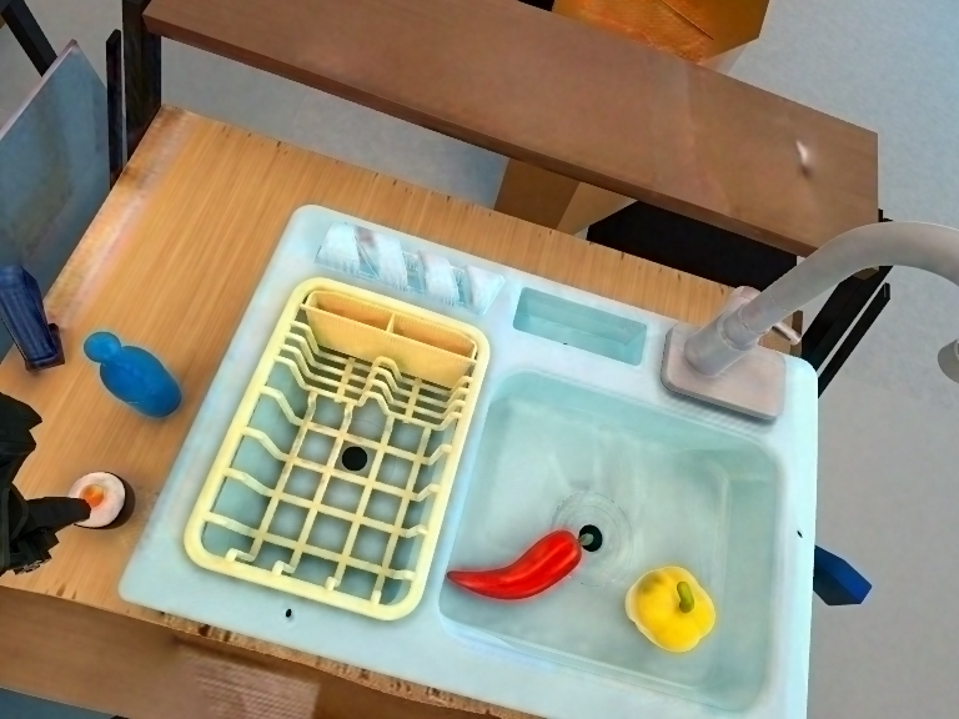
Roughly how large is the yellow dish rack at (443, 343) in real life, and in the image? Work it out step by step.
True size ≈ 18.3 cm
Edges: (294, 593), (382, 294)
Size in pixels = √((382 − 294)² + (593 − 294)²) = 312 px
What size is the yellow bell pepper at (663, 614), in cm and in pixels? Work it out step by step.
True size ≈ 4.6 cm
Edges: (643, 633), (697, 583)
Size in pixels = √((697 − 643)² + (633 − 583)²) = 74 px
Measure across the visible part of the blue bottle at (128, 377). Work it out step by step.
True size ≈ 3.4 cm
Edges: (116, 397), (147, 350)
Size in pixels = √((147 − 116)² + (397 − 350)²) = 56 px
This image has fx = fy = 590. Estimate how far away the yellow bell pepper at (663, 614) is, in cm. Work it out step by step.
Depth = focal length × true size ÷ size in pixels = 590 × 4.6 ÷ 74 = 36.7 cm
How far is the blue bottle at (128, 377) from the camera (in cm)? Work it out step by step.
Depth = focal length × true size ÷ size in pixels = 590 × 3.4 ÷ 56 = 35.8 cm
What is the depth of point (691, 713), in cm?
33.3
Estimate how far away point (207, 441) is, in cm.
34.1
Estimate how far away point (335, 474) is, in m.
0.390
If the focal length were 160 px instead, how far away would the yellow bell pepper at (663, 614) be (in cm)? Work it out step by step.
Depth = focal length × true size ÷ size in pixels = 160 × 4.6 ÷ 74 = 9.9 cm
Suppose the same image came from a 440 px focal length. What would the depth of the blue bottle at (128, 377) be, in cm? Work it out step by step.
Depth = focal length × true size ÷ size in pixels = 440 × 3.4 ÷ 56 = 26.7 cm
